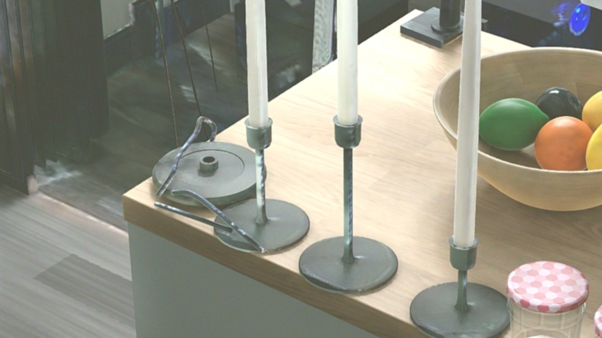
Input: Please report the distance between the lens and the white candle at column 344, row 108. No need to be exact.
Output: It's roughly 2.1 meters from the lens.
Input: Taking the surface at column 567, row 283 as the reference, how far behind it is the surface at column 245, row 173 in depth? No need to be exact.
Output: I'd say 0.3 meters.
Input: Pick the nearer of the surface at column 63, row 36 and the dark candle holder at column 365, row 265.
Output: The dark candle holder at column 365, row 265 is nearer.
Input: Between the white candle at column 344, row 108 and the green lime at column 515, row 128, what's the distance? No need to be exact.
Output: The distance is about 0.3 meters.
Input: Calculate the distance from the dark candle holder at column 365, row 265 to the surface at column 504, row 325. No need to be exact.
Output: About 0.2 meters apart.
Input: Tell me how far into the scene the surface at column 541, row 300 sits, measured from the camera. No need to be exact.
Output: Around 2.0 meters.
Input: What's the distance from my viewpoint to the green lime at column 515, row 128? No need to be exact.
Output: Estimated at 2.3 meters.
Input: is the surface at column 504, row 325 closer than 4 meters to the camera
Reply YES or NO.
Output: YES
